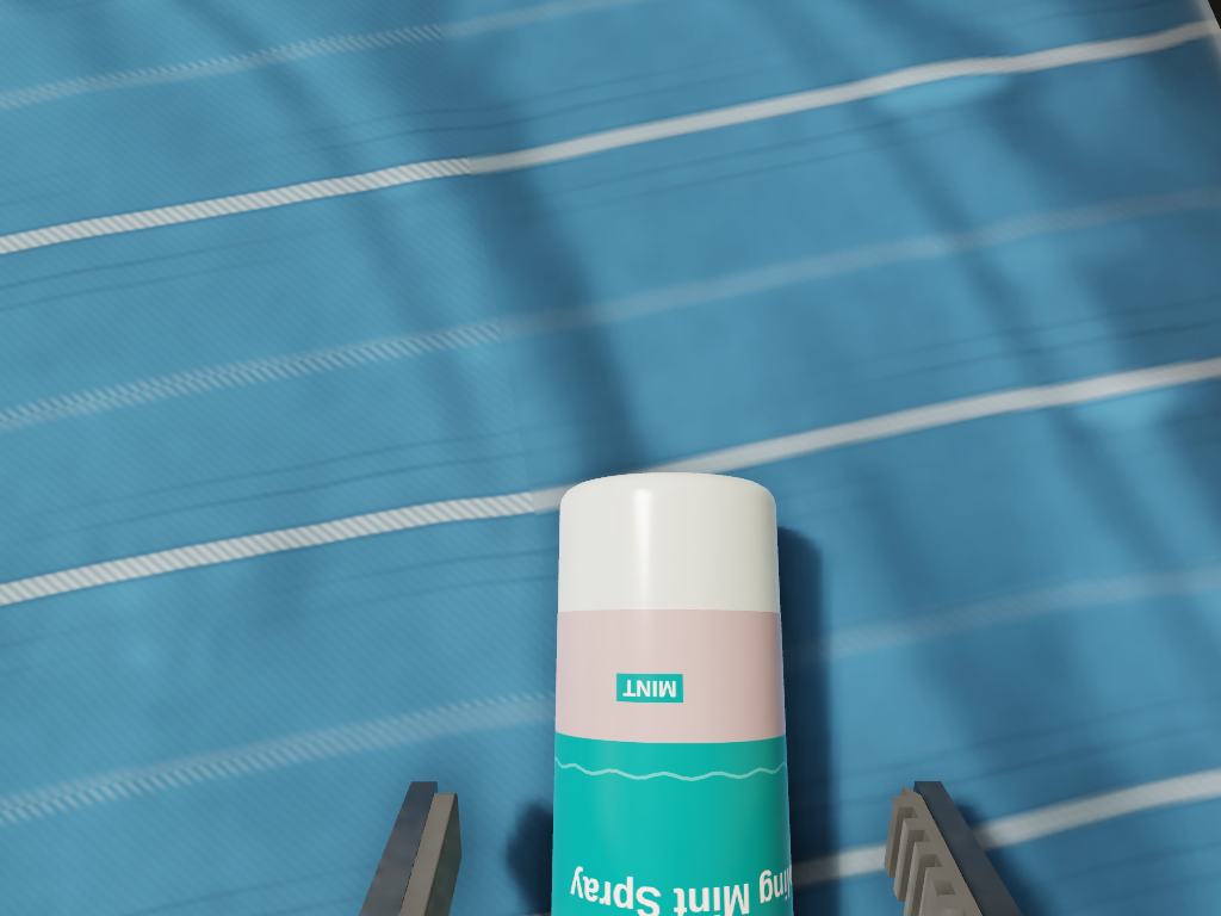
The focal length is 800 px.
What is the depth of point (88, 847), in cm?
13.2
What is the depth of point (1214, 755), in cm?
13.4
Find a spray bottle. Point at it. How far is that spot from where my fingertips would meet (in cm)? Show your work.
Where the fingertips would meet: pixel (675, 822), depth ≈ 11.2 cm
Spray bottle: pixel (655, 735), depth ≈ 10.4 cm
Ahead = object depth − fingertip depth = 10.4 − 11.2 = -0.8 cm
Right of the fingertips ≈ -0.3 cm
Down from the fingertips ≈ -1.5 cm
Total distance = √(ahead² + right² + down²) = √((-0.8)² + (-0.3)² + (-1.5)²) = 1.7 cm
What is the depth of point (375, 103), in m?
0.16
